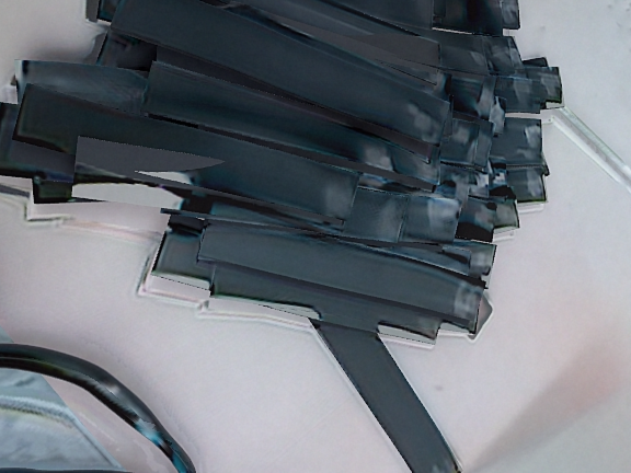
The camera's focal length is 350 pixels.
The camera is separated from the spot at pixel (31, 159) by 0.114m.
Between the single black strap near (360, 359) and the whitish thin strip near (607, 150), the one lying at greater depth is the whitish thin strip.
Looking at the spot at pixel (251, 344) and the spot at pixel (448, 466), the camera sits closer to the spot at pixel (251, 344).
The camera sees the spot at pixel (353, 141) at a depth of 0.133m.
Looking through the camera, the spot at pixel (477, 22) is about 0.164m away.
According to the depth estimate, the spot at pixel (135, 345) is 0.127m from the camera.
